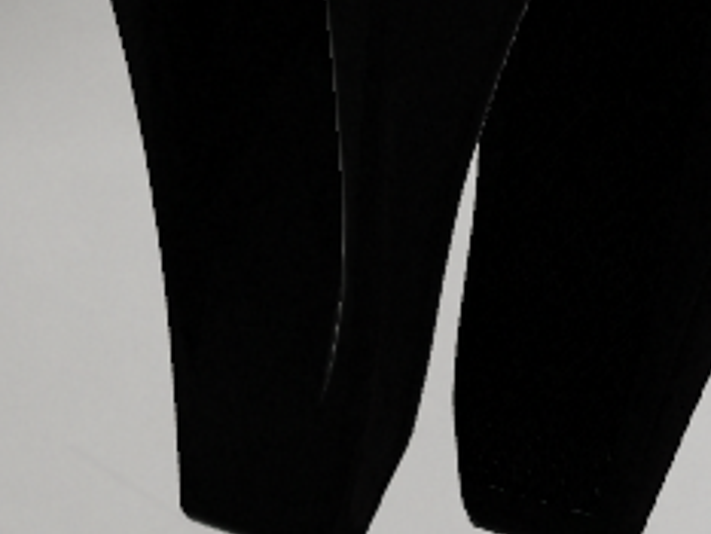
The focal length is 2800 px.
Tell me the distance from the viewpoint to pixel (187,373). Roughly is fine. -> 26cm or so.
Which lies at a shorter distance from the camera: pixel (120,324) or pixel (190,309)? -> Pixel (190,309) is closer to the camera.
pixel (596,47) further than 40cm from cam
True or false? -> False.
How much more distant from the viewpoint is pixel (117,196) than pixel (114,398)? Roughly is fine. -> Pixel (117,196) sits 7cm further back.
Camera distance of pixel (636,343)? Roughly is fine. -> The camera is 27cm from pixel (636,343).
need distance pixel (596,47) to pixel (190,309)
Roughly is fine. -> Around 5cm.
